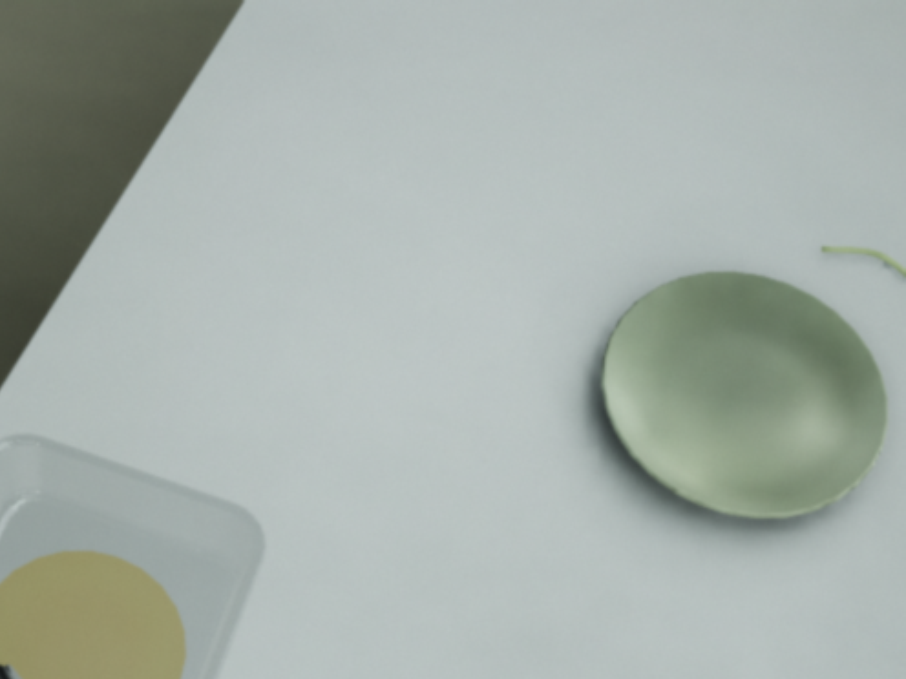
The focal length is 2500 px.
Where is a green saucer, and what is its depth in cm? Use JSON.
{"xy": [702, 349], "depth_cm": 147.3}
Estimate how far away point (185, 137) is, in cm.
152.9
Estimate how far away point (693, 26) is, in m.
1.596
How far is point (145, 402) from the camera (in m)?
1.438
